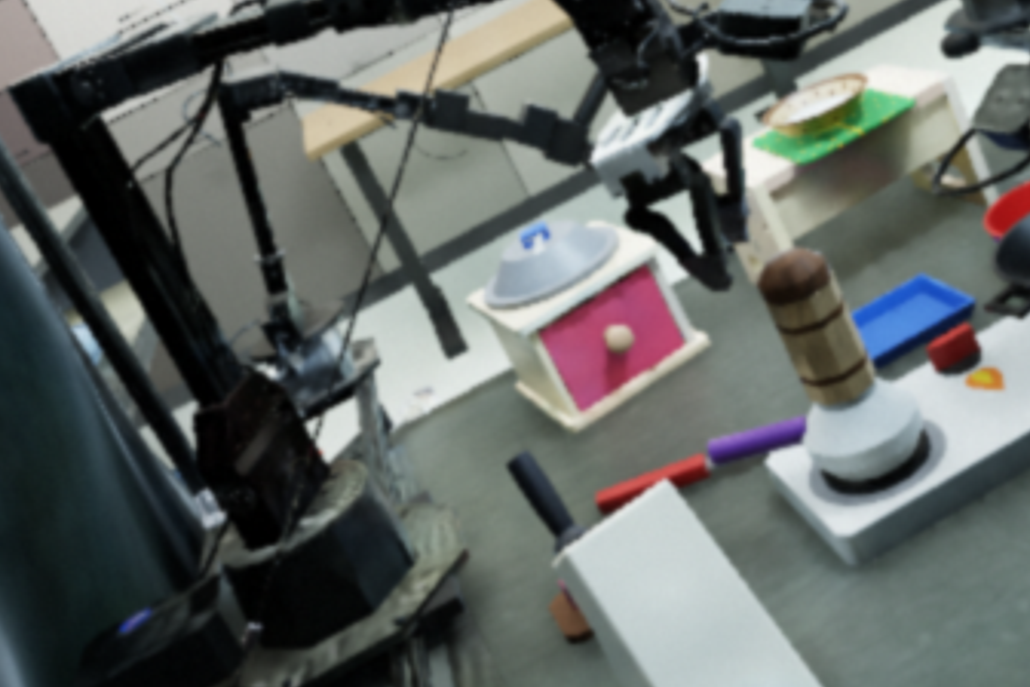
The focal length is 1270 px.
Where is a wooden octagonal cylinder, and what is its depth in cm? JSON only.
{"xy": [820, 338], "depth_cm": 76.9}
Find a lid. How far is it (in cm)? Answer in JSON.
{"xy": [547, 246], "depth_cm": 112.5}
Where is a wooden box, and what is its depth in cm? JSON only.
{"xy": [620, 338], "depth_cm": 108.7}
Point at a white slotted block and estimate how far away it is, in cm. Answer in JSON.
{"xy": [718, 630], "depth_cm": 65.7}
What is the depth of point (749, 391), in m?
1.029
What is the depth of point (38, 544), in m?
0.978
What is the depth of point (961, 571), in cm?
72.3
